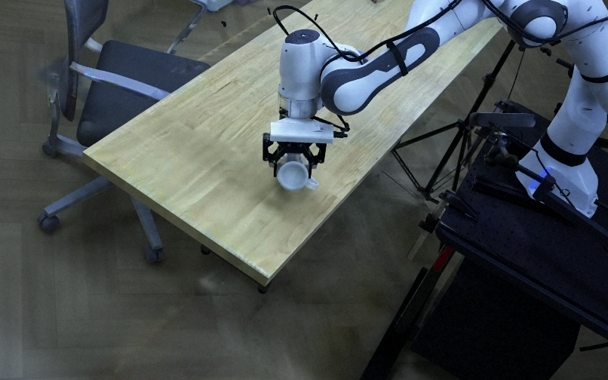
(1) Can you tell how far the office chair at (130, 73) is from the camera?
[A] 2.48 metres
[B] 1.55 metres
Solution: [A] 2.48 metres
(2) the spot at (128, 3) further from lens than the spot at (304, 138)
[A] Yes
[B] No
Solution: [A] Yes
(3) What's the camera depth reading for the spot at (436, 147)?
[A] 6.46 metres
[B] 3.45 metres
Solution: [B] 3.45 metres
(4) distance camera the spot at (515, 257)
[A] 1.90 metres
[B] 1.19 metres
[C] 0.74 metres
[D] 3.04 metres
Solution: [A] 1.90 metres
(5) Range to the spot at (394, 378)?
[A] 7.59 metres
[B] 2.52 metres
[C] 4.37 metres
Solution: [B] 2.52 metres
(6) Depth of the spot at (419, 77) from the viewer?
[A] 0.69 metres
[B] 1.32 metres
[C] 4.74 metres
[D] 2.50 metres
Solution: [D] 2.50 metres
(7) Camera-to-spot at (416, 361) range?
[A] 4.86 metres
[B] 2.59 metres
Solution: [B] 2.59 metres
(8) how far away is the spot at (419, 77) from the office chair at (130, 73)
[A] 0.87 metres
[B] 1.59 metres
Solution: [A] 0.87 metres
